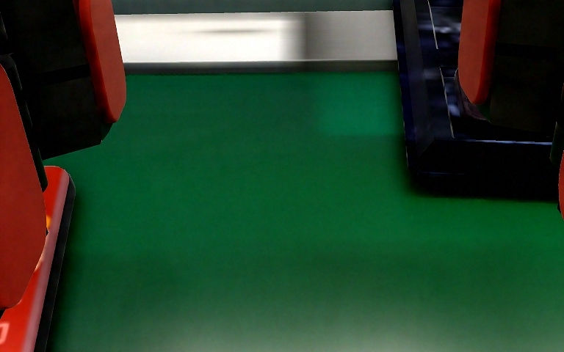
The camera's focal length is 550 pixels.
Query: Looking at this photo, what's the depth of the surface at (339, 198)?
Result: 227 mm, roughly.
Query: In this picture, how far from the camera is the surface at (31, 232)?
Result: Roughly 87 mm.
Query: So which is further, the surface at (413, 294) or the surface at (130, 33)?
Result: I'd go with the surface at (130, 33).
Query: Estimate depth: the surface at (141, 303).
Result: 196 mm from the camera.
Query: Guess how far the surface at (87, 274) is from the lens.
Result: Roughly 205 mm from the viewpoint.
Query: Need depth of the surface at (477, 26) from the camera.
Result: 136 mm.
